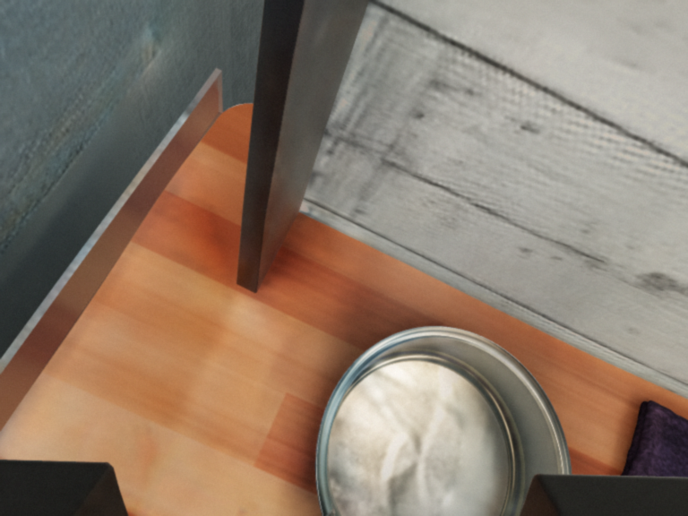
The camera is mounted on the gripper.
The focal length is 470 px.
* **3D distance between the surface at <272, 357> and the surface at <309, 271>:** 4.2 cm.
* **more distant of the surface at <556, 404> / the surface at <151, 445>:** The surface at <556, 404>.
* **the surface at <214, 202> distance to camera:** 21.4 cm.
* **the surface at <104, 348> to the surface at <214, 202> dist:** 7.6 cm.
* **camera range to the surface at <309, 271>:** 21.3 cm.
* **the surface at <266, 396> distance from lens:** 19.0 cm.
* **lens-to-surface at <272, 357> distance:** 19.6 cm.
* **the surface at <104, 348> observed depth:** 18.3 cm.
